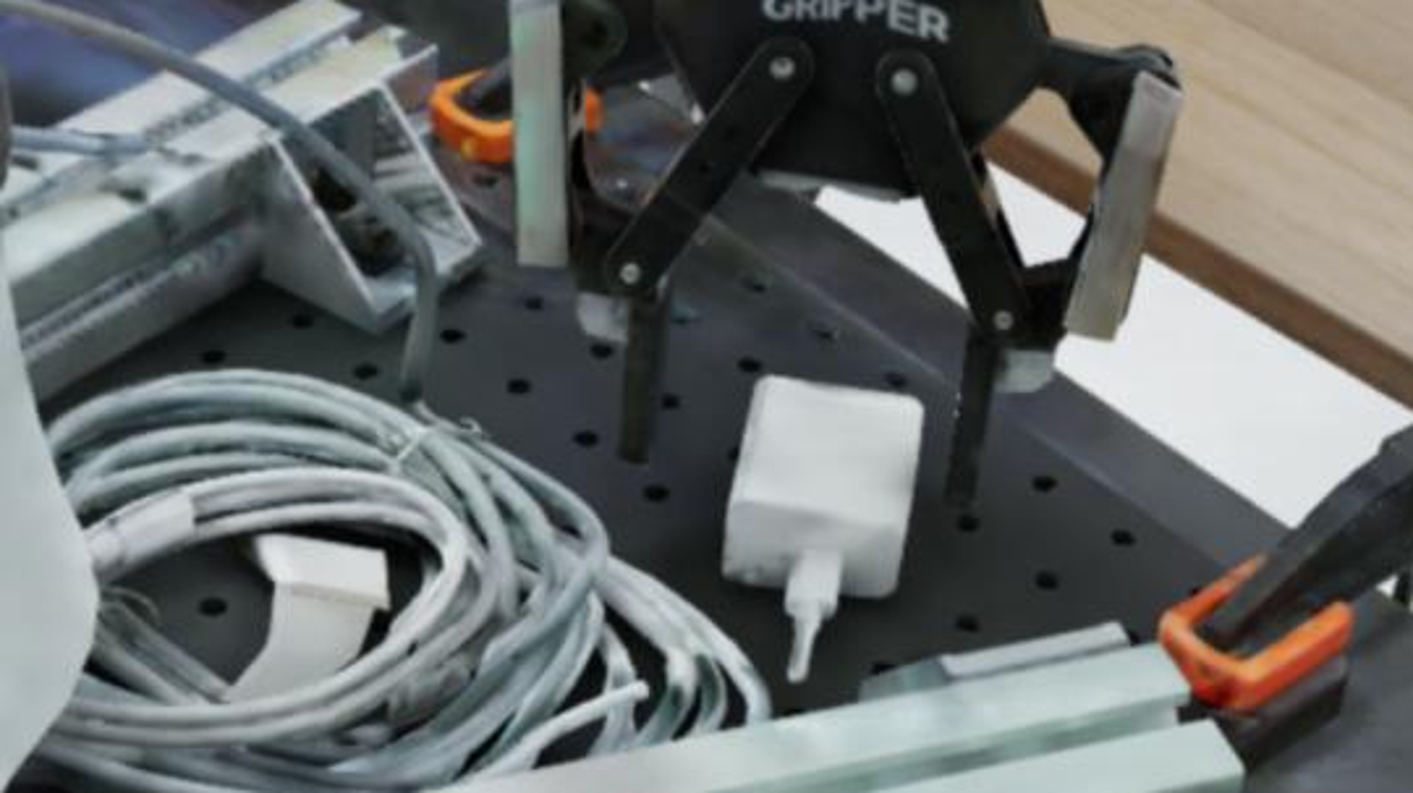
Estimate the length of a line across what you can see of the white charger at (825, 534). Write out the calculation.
Real size ~ 3.8 cm
Edge pixels: (728, 518), (902, 547)
Apparent size = sqrt((902 - 728)**2 + (547 - 518)**2) = 176 px
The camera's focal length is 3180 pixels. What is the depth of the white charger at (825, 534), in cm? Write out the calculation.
Depth = focal length * real size / apparent size = 3180 * 3.8 / 176 = 68.7 cm
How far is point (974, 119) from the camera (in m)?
0.667
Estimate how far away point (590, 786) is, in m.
0.583
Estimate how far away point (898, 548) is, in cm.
69.0
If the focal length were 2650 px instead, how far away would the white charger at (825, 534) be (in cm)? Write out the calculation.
Depth = focal length * real size / apparent size = 2650 * 3.8 / 176 = 57.2 cm
